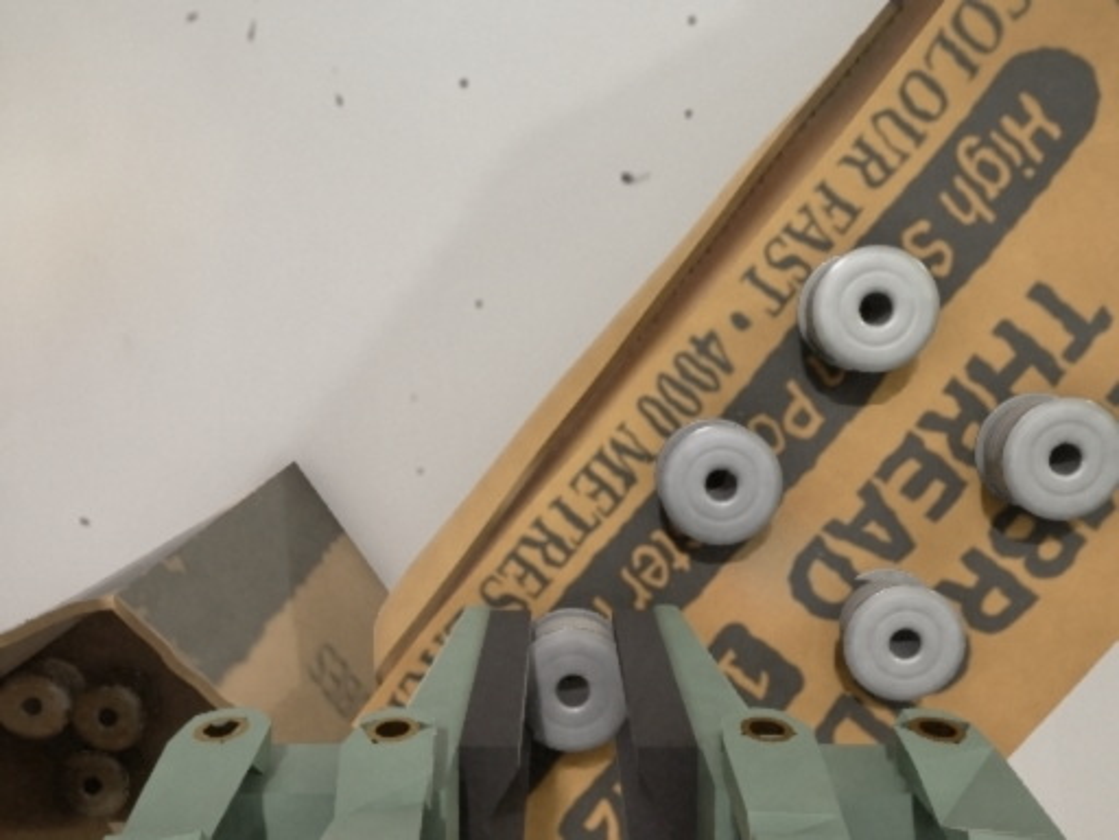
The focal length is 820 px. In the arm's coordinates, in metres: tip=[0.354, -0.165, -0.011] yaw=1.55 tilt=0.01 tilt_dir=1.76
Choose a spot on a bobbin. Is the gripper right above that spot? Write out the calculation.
Bobbin: pixel (130, 707)
Where the gripper would land: (570, 645)
Offset right in the image ≈ -0.130 m
Offset up in the image ≈ -0.052 m
Image right, in the arm's axes = (cos(yaw), sin(yaw)) = (cos(1.55), sin(1.55)) = (0.021, 1.000)
Image up, in the arm's axes = (-sin(yaw), cos(yaw)) = (-1.000, 0.021)
Move = offset right * image right + offset up * image up = -0.130 * (0.021, 1.000) + (-0.052) * (-1.000, 0.021) = (0.049, -0.131) m
Target = tip + move = (0.354, -0.165) + (0.049, -0.131) = (0.403, -0.296) m
Length of the move = sqrt(0.049^2 + (-0.131)^2) = 0.140 m
Lined up (within 0.02 m)? 0.140 >= 0.02, so no
